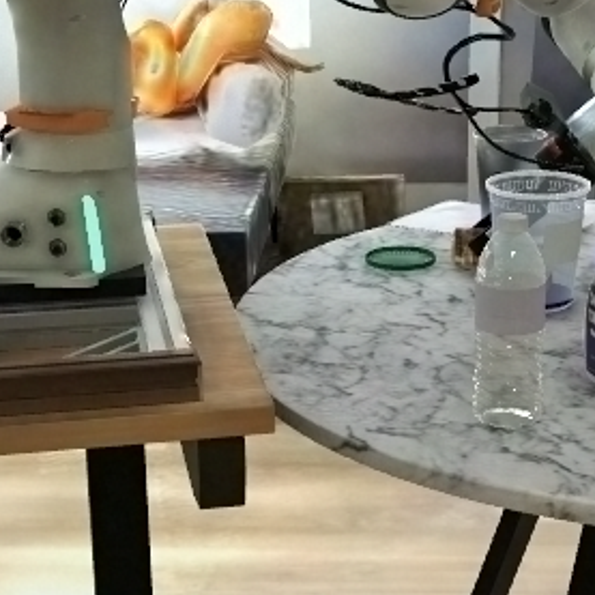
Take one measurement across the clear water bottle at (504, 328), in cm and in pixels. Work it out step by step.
True size ≈ 6.4 cm
Opposite edges: (475, 328), (545, 330)
Size in the image = √((545 − 475)² + (330 − 328)²) = 70 px
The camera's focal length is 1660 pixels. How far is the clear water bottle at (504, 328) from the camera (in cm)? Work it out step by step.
Distance from the camera = focal length × true size / size in the image = 1660 × 6.4 / 70 = 151.8 cm
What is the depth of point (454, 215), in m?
2.240
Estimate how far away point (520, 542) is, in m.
2.104
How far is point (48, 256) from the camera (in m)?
1.616
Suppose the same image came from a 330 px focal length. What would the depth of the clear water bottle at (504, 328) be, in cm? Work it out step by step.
Distance from the camera = focal length × true size / size in the image = 330 × 6.4 / 70 = 30.2 cm
